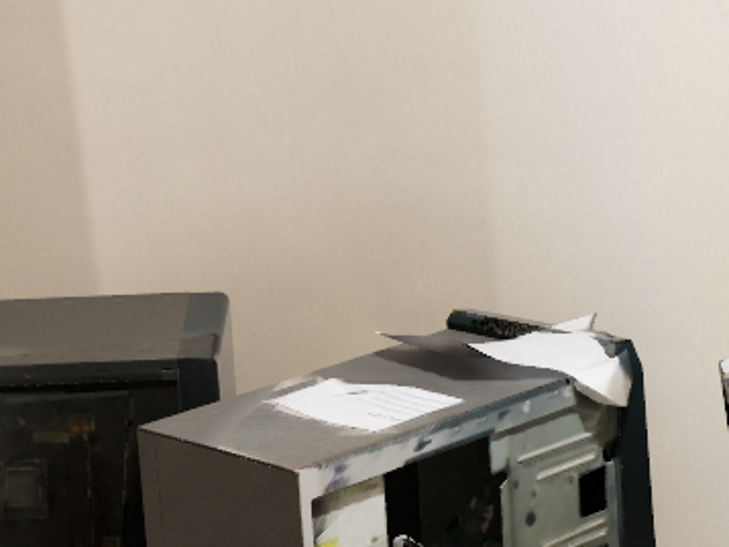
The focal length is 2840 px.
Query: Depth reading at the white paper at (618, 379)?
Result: 2.21 meters
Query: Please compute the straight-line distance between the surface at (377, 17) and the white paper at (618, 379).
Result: 0.44 meters
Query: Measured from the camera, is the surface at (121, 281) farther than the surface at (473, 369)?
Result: Yes
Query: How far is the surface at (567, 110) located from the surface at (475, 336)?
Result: 0.25 meters
